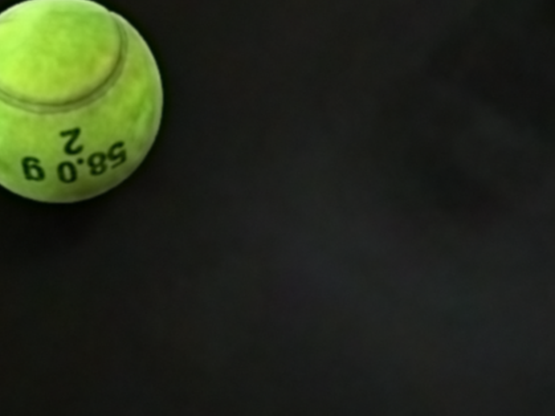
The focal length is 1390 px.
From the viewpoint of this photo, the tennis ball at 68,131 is 41 centimetres away.
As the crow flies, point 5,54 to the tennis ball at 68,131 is 3 centimetres.
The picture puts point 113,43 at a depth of 42 centimetres.
